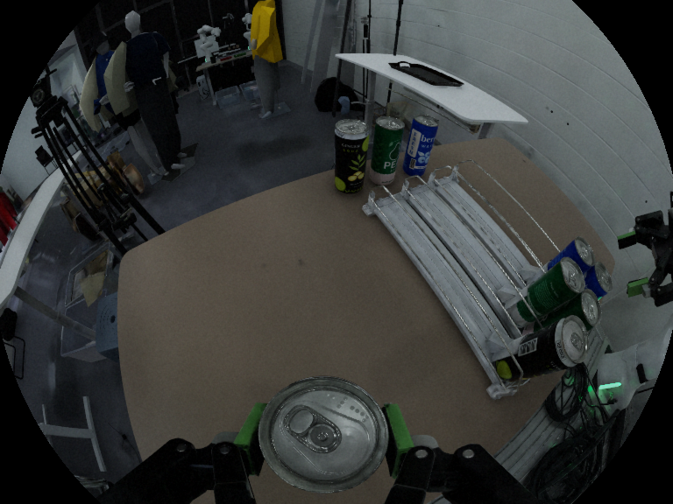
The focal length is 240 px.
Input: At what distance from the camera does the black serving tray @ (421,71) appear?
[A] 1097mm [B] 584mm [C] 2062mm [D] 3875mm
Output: [A] 1097mm
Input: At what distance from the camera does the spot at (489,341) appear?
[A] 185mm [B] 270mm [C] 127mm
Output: [B] 270mm
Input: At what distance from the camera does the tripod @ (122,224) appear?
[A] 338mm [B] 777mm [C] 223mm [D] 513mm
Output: [B] 777mm
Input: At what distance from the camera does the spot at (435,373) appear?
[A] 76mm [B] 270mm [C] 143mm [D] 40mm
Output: [B] 270mm
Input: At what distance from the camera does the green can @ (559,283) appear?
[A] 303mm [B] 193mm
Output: [B] 193mm
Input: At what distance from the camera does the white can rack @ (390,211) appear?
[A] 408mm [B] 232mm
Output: [A] 408mm
